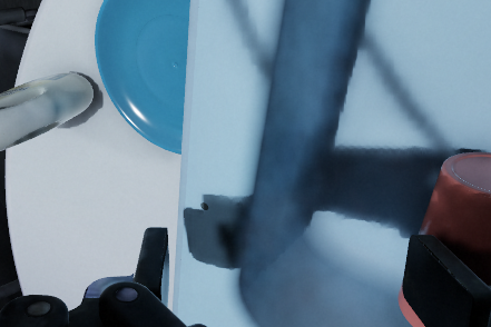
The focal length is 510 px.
The axial distance from the jaws to the bottle is 106 mm.
The gripper-frame move from the fingertips to pixel (419, 127) is 47 mm right, 37 mm up and 17 mm forward.
Pixel (131, 241) is at a depth of 360 mm.
In the wrist view, the vertical jog that puts the tool tip in line with the bottle is 17 mm up.
Looking down the gripper's axis, the fingertips are behind pixel (96, 156) by 169 mm.
To center on the bottle, the arm must translate left.
